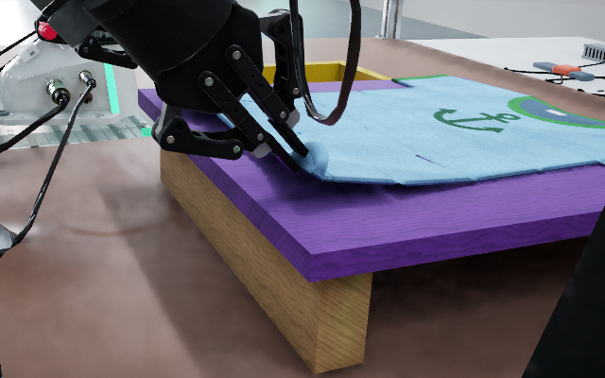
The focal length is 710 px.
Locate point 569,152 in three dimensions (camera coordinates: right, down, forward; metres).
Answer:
(0.254, -0.035, 0.678)

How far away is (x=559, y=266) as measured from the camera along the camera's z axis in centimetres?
70.5

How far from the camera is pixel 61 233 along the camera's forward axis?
27.53 inches

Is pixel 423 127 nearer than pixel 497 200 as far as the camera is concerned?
No

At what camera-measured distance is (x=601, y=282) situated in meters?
0.157

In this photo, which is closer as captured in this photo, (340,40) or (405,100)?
(405,100)

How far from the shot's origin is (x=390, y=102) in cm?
82.5

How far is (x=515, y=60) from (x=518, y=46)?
0.847 ft

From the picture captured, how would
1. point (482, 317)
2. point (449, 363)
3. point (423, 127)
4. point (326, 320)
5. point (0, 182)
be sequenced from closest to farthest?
point (326, 320) → point (449, 363) → point (482, 317) → point (423, 127) → point (0, 182)

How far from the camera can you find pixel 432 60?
5.741 ft

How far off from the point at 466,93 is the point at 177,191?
0.384 meters

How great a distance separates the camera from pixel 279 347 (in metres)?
0.543

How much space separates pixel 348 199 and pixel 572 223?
6.73 inches

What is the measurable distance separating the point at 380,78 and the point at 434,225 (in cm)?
72.6

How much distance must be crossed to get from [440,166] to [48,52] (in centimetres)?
62.5

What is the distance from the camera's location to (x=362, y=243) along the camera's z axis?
465 millimetres

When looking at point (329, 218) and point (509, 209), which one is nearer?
point (329, 218)

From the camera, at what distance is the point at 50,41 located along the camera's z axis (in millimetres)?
989

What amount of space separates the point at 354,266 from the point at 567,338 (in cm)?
30.4

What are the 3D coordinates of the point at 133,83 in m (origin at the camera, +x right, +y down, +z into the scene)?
(-0.251, -0.157, 1.061)

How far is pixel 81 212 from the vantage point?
759mm

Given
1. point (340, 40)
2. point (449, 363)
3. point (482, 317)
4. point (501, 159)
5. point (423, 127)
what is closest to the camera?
point (449, 363)

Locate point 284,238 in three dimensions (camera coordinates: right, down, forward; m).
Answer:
(-0.012, 0.033, 0.481)
